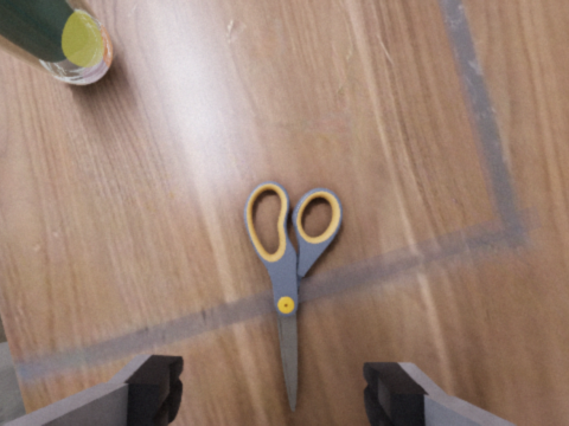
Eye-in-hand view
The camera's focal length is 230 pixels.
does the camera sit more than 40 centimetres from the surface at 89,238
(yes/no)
no
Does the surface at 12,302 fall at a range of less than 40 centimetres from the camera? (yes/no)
yes
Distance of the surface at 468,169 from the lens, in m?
0.224 metres
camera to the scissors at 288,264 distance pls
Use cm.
19.7 centimetres
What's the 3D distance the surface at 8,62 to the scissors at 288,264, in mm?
318 millimetres
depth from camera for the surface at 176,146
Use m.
0.199 metres
